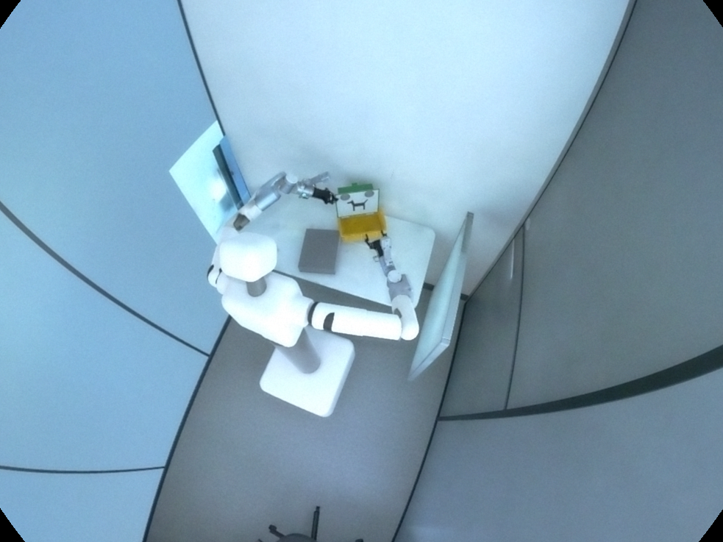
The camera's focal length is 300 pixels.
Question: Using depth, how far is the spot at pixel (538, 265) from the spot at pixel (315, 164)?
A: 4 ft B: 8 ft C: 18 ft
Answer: A: 4 ft

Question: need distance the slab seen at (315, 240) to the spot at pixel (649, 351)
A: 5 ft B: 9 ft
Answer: A: 5 ft

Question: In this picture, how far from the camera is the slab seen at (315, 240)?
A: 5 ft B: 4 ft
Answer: A: 5 ft

